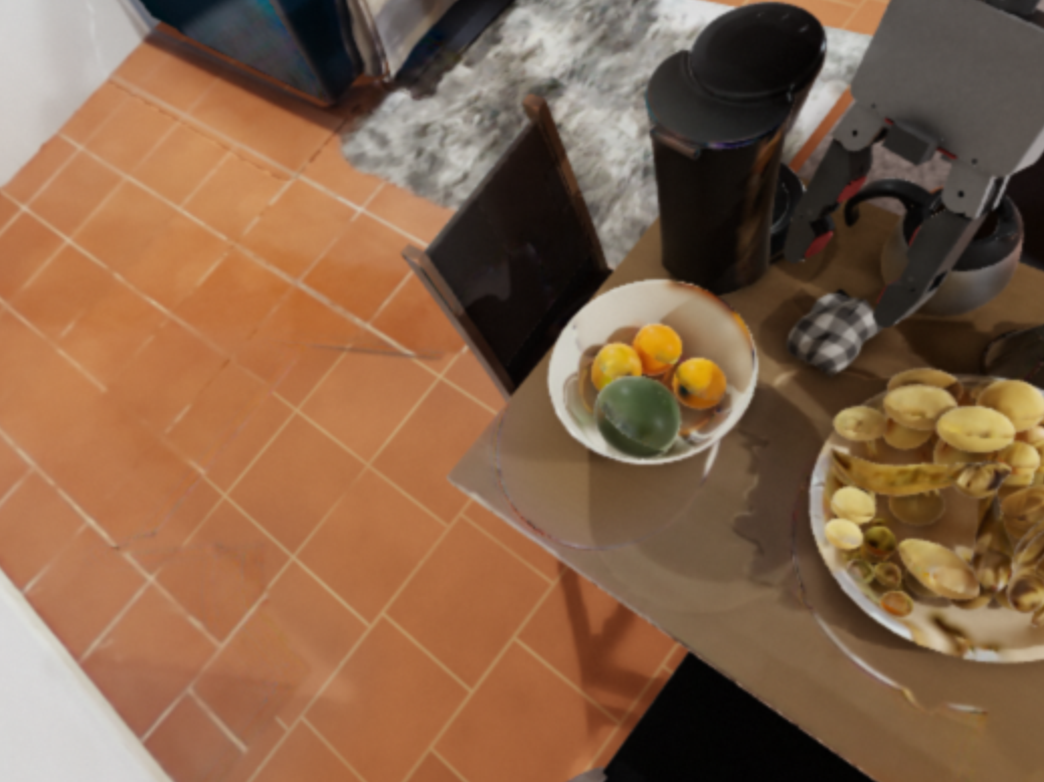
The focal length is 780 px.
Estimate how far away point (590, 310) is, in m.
1.01
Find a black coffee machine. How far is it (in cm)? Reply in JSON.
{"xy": [717, 204], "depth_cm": 90.0}
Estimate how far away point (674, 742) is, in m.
1.11
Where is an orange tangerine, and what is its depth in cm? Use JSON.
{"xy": [705, 382], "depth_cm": 95.4}
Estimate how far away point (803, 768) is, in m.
1.06
